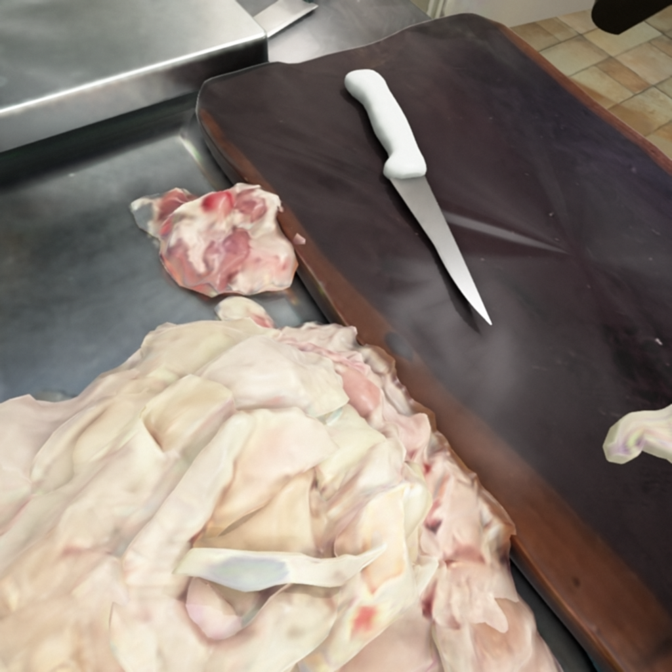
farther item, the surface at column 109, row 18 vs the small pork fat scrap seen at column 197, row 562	The surface at column 109, row 18.
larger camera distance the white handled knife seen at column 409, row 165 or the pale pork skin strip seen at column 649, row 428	The white handled knife.
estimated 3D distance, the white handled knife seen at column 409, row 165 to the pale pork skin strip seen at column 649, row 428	28.6 cm.
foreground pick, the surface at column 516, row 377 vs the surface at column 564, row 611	The surface at column 564, row 611.
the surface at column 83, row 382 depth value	32.0 cm.
